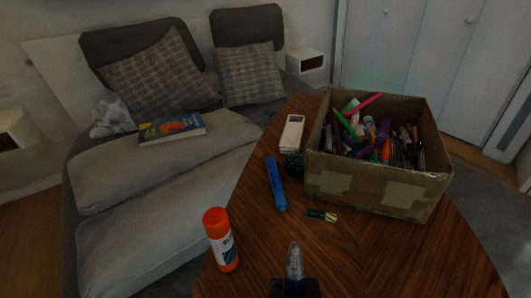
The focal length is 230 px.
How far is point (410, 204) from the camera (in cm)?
34.5
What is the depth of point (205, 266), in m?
0.31
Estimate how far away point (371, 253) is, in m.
0.33
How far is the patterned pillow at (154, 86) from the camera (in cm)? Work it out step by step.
Real size: about 46.1 cm
Endpoints: (126, 106), (193, 61)
Size in pixels = sqrt((193 - 126)^2 + (106 - 61)^2) = 81 px
Distance = focal length * real size / size in pixels = 230 * 46.1 / 81 = 130.9 cm
